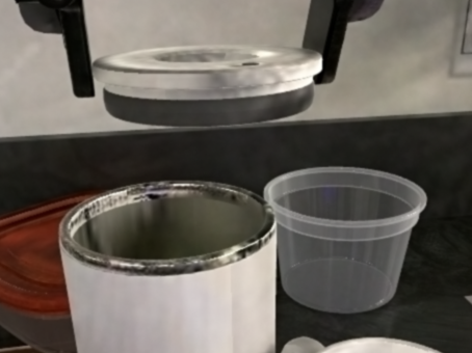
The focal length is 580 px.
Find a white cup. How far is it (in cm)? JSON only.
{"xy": [195, 329], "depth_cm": 22.4}
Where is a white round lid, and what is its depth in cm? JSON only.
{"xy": [234, 72], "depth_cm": 17.4}
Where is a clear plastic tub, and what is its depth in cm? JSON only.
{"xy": [351, 251], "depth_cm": 38.7}
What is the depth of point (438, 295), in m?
0.44
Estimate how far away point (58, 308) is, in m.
0.33
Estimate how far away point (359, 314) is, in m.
0.42
